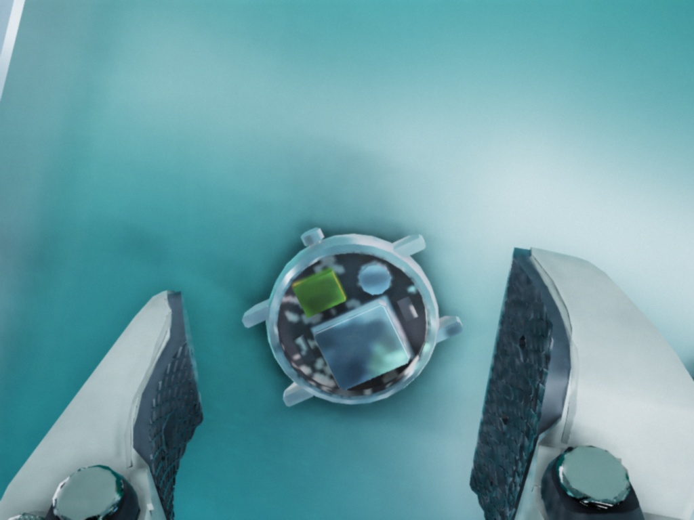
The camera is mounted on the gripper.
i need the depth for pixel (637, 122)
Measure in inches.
5.7 inches
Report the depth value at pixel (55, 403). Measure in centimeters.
16.0 centimeters
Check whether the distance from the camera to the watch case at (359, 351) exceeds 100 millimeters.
Yes
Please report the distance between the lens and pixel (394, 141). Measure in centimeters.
14.6 centimeters
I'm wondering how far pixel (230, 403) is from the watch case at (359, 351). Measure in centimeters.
3.6 centimeters
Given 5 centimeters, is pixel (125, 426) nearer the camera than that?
No
